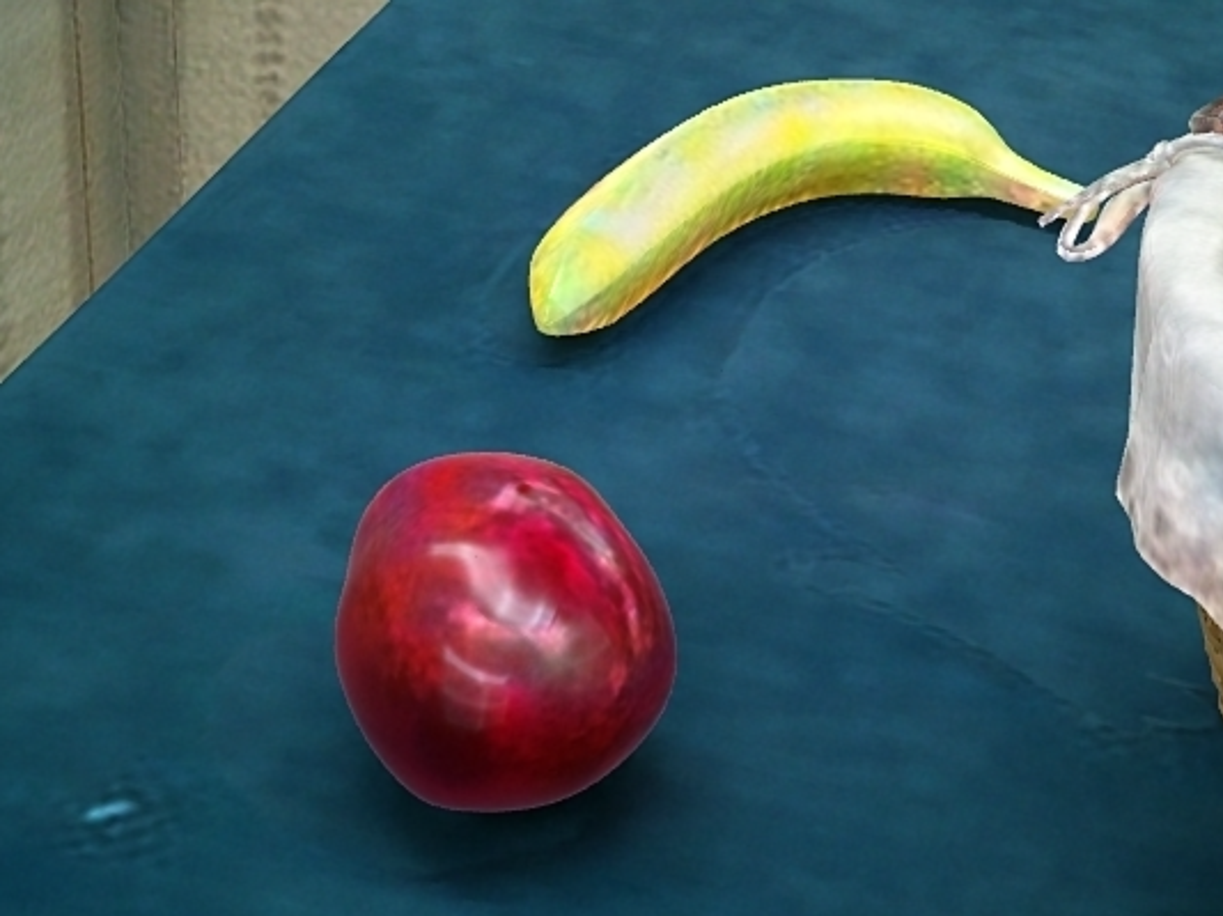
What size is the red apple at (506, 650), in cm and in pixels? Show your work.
Actual size ≈ 8.3 cm
Edges: (414, 466), (577, 791)
Apparent size = √((577 - 414)² + (791 - 466)²) = 364 px
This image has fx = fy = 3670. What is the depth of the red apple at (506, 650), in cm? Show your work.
Distance from the camera = focal length · actual size / apparent size = 3670 · 8.3 / 364 = 83.7 cm
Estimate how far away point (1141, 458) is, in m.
0.778
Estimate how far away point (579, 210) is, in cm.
106.3
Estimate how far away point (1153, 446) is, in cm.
77.0
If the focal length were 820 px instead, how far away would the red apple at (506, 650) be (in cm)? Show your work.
Distance from the camera = focal length · actual size / apparent size = 820 · 8.3 / 364 = 18.7 cm
